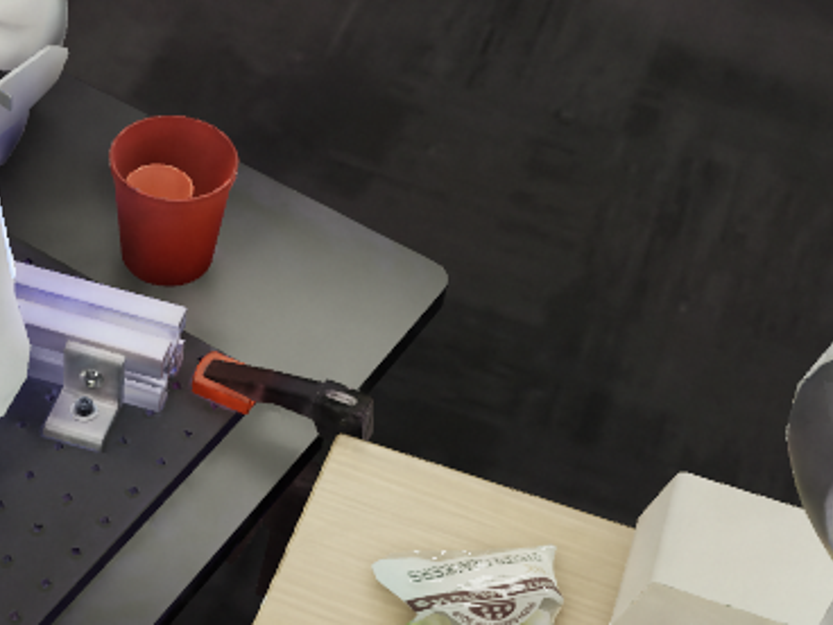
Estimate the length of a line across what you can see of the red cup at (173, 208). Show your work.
Physical size: about 10.3 cm
Edges: (173, 116), (173, 287)
Size in pixels = 287 - 116 = 171 px
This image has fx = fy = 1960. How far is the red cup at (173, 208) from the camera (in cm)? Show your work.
Distance = focal length * physical size / size in pixels = 1960 * 10.3 / 171 = 118.1 cm
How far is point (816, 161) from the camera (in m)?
2.447
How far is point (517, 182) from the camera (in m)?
2.358
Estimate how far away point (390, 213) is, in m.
2.295
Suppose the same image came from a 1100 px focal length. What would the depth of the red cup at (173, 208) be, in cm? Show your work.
Distance = focal length * physical size / size in pixels = 1100 * 10.3 / 171 = 66.3 cm
